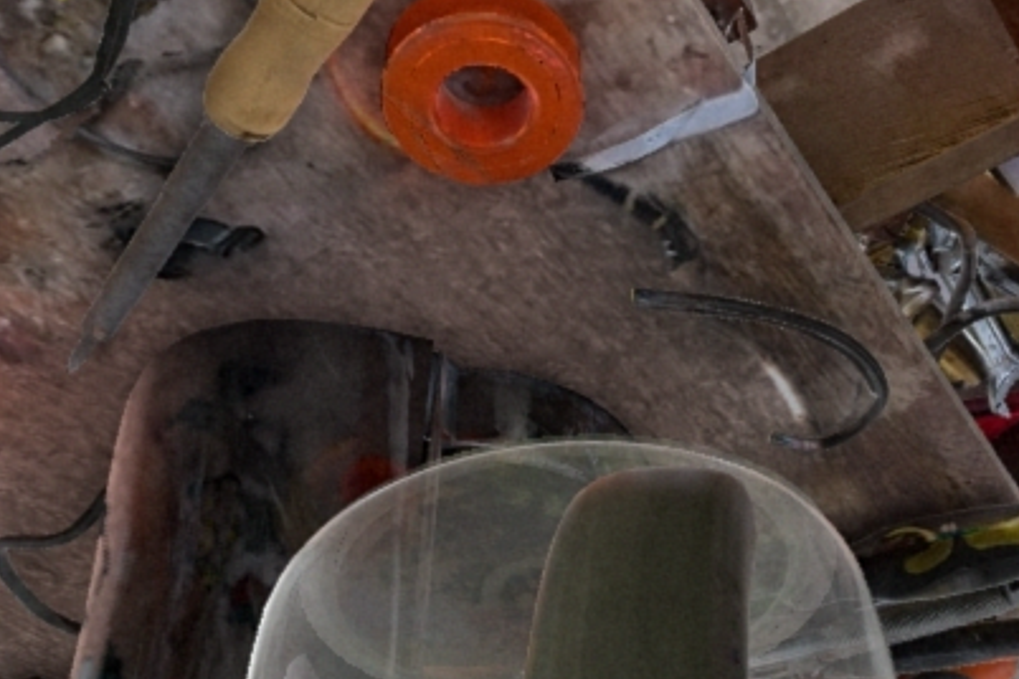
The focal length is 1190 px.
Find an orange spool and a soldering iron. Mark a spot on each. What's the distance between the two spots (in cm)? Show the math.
Orange spool: pixel (449, 21), depth ≈ 28.7 cm
Soldering iron: pixel (323, 6), depth ≈ 27.6 cm
Difference across the image ≈ 2.8 cm
Depth difference = 28.7 - 27.6 = 1.1 cm
Straight-line distance = sqrt(difference across the image^2 + depth difference^2) = sqrt(2.8^2 + 1.1^2) = 3.0 cm
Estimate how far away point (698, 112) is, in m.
0.334
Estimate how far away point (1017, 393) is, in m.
0.615
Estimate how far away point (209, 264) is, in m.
0.362
